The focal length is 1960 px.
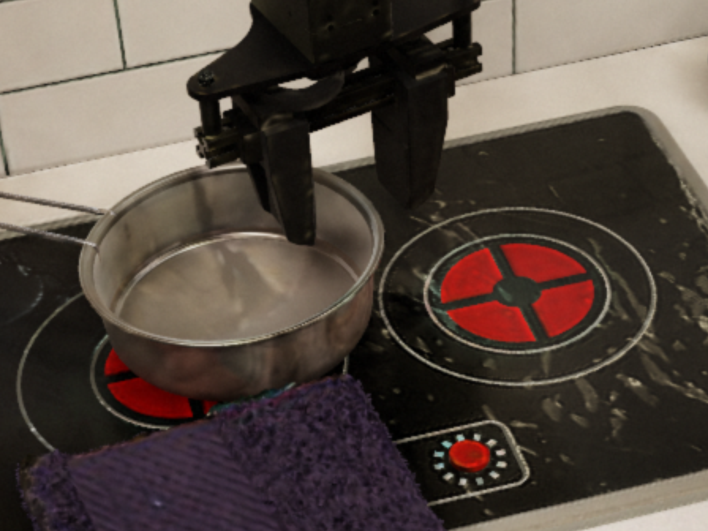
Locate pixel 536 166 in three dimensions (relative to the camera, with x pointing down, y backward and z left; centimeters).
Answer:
(-3.5, -70.9, -6.6)

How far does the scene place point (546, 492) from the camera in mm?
583

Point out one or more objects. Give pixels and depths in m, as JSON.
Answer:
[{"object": "metal pot", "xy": [150, 283], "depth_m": 0.668}]

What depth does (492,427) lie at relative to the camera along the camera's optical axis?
1.987 feet

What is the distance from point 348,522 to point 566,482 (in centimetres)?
7.1

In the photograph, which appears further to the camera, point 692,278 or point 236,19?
point 236,19

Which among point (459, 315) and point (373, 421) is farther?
point (459, 315)

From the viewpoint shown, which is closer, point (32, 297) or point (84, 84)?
point (32, 297)

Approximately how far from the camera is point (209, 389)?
2.013ft

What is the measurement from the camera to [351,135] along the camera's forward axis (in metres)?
0.738

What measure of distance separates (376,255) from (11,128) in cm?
17.0

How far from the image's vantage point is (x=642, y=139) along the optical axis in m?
0.718

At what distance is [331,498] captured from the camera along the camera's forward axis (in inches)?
22.19

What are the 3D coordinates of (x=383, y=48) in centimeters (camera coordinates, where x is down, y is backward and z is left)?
(-6.7, -61.1, -0.9)

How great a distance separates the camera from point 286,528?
556mm

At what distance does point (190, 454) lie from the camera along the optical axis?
0.585 metres

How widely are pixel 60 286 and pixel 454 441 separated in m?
0.156

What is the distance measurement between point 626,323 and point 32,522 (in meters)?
0.204
